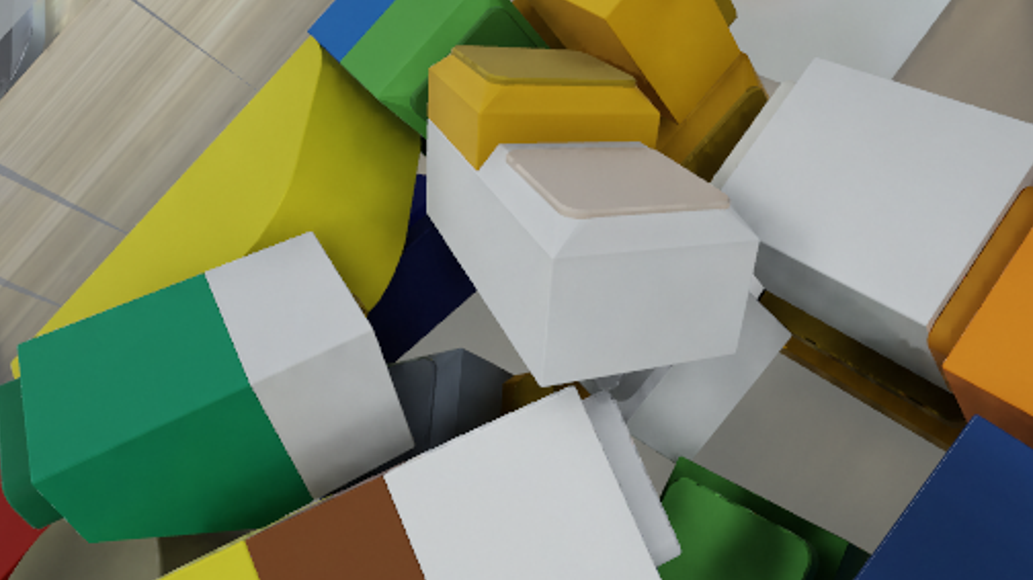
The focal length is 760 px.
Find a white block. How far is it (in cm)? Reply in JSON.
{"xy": [896, 210], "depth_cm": 10.7}
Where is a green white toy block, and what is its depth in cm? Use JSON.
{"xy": [265, 410], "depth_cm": 11.9}
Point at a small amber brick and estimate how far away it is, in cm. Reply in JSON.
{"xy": [677, 44], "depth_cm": 13.8}
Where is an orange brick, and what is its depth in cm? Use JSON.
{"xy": [1025, 324], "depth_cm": 9.2}
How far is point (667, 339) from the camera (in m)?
0.108
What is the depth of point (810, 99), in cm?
12.1
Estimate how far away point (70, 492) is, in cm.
10.7
